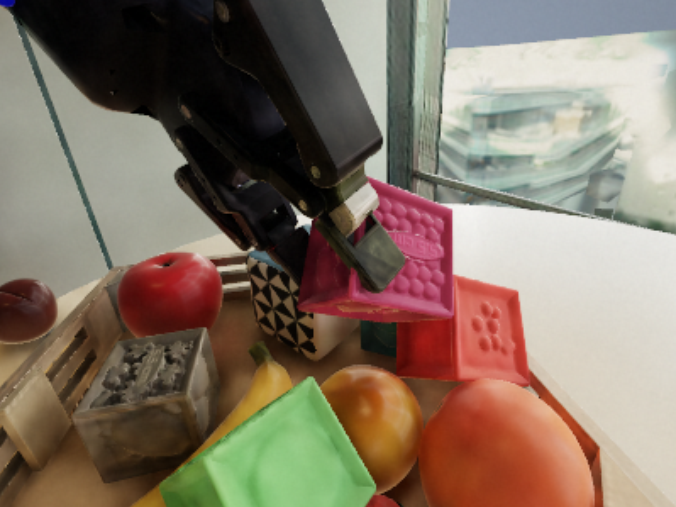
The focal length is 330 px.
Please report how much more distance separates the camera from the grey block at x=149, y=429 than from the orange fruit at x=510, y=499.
6.4cm.

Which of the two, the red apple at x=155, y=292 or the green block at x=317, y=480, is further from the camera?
The red apple.

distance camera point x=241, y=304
34.3cm.

